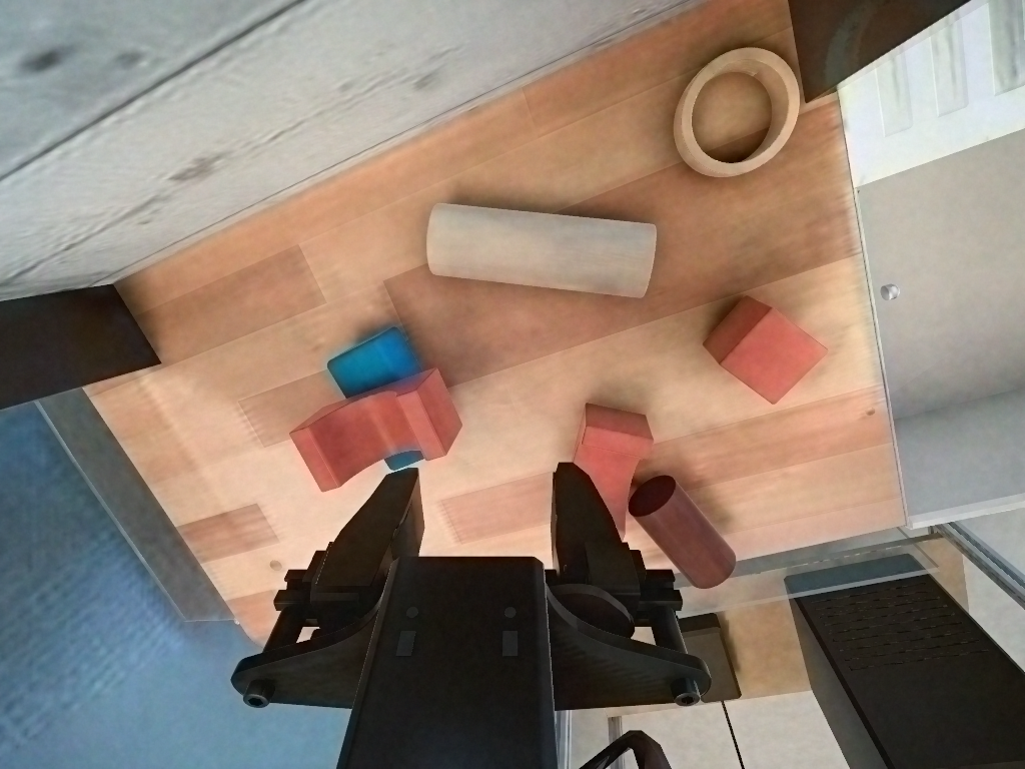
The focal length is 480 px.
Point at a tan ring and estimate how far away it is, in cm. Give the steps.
Pixel: (788, 98)
Opposite edges: (697, 74), (776, 153)
Size in the image = √((776 − 697)² + (153 − 74)²) = 112 px
True size ≈ 4.1 cm
Depth = focal length × true size ÷ size in the image = 480 × 4.1 ÷ 112 = 17.6 cm
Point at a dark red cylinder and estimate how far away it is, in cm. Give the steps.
Pixel: (679, 536)
Opposite edges: (661, 550), (704, 515)
Size in the image = √((704 − 661)² + (550 − 515)²) = 55 px
True size ≈ 2.7 cm
Depth = focal length × true size ÷ size in the image = 480 × 2.7 ÷ 55 = 23.6 cm
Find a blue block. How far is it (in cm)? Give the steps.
Pixel: (361, 365)
Opposite edges: (337, 384), (409, 348)
Size in the image = √((409 − 337)² + (384 − 348)²) = 80 px
True size ≈ 3.7 cm
Depth = focal length × true size ÷ size in the image = 480 × 3.7 ÷ 80 = 22.2 cm
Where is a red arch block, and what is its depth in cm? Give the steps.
Pixel: (348, 444)
Opposite edges: (303, 459), (454, 406)
Size in the image = √((454 − 303)² + (459 − 406)²) = 160 px
True size ≈ 6.6 cm
Depth = focal length × true size ÷ size in the image = 480 × 6.6 ÷ 160 = 19.8 cm
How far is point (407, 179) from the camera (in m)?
0.21
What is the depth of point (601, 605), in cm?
10.4
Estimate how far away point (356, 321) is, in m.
0.24
